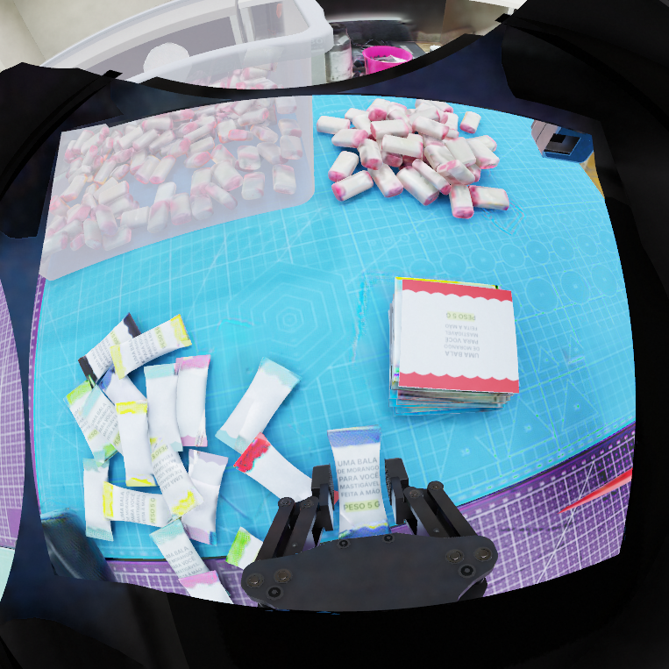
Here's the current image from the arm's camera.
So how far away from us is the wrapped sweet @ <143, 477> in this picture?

The depth is 190 mm.

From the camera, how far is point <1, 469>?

About 196 mm.

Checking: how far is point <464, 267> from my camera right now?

Roughly 244 mm.

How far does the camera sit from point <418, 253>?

Roughly 250 mm.

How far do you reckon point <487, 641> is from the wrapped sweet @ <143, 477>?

My estimate is 236 mm.

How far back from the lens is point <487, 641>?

It's roughly 13 mm from the lens.

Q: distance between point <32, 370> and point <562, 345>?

Around 451 mm, point to point.

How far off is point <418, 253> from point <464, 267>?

approx 37 mm

